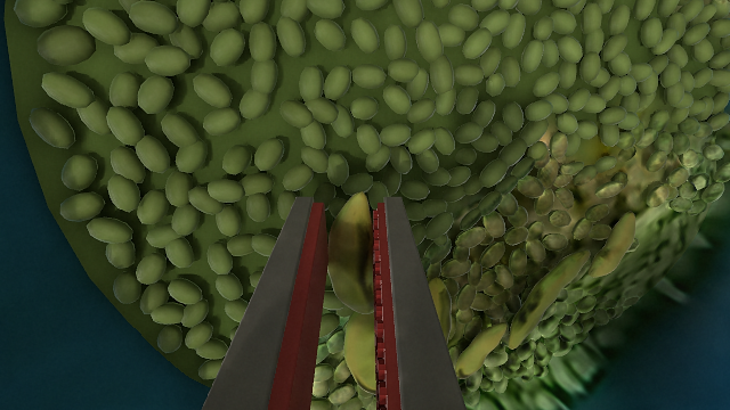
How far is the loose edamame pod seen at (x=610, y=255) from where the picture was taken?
6 in
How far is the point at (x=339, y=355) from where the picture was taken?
6 in
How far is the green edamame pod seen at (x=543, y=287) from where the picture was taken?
6 in
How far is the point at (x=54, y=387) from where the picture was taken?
4 in
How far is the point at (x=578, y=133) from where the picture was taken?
6 in
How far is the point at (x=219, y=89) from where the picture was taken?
4 in
